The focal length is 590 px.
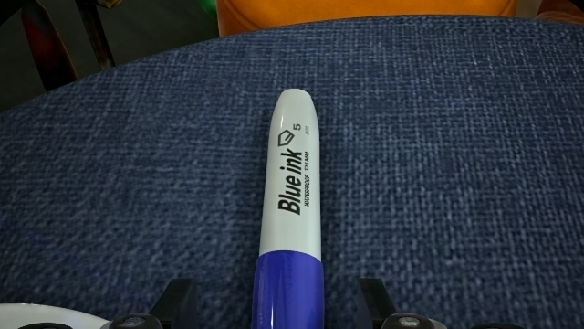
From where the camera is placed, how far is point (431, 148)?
248 millimetres

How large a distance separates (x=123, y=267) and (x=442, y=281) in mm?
113

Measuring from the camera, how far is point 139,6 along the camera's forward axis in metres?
1.54

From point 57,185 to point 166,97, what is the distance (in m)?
0.06

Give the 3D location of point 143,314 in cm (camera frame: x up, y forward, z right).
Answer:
(-3.6, 14.4, -3.6)

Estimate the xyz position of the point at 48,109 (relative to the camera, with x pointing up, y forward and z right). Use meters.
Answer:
(0.025, 0.266, -0.109)

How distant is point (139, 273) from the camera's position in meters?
0.21

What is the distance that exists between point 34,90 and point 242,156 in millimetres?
1235

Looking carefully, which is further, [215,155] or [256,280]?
[215,155]

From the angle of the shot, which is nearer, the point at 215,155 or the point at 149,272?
the point at 149,272

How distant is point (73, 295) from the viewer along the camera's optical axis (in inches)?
8.07

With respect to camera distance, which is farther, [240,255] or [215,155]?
[215,155]

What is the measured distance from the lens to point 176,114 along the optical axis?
0.863 feet

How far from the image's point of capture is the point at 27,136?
0.26 m

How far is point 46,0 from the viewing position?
5.137 feet

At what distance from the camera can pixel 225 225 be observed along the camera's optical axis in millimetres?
224

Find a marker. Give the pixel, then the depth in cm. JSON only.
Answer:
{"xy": [290, 212], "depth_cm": 20.5}

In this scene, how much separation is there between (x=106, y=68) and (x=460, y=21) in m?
0.28
